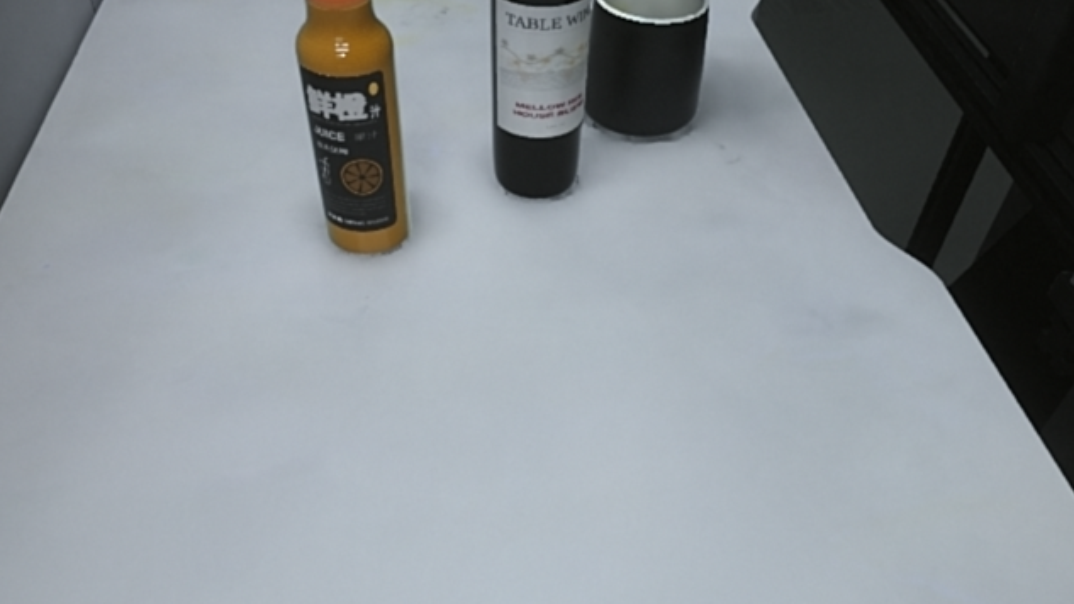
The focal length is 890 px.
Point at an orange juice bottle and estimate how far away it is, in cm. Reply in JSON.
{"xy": [357, 146], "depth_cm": 50.5}
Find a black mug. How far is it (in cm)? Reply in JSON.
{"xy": [654, 56], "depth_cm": 62.1}
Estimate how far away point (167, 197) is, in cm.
59.7
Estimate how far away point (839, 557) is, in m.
0.430
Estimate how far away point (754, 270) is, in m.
0.573
